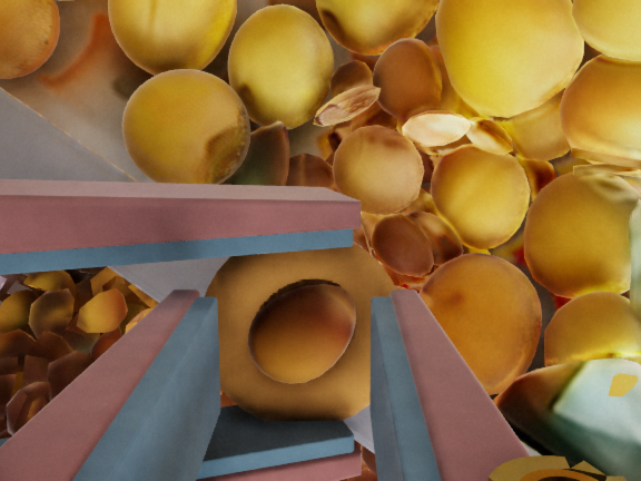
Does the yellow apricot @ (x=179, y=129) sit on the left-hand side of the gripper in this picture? Yes.
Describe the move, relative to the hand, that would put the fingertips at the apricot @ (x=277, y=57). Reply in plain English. 10 mm to the left, 51 mm up and 108 mm forward from the fingertips.
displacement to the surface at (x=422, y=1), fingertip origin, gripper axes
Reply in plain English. Should be 32 mm to the right, 68 mm up and 118 mm forward.
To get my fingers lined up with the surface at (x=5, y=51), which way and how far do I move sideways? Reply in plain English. Maybe 94 mm to the left.
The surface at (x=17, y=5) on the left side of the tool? Yes.
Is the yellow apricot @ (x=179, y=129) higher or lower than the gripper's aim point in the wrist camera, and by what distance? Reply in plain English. Jog 31 mm up.
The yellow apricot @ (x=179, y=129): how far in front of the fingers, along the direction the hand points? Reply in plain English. Something like 95 mm.
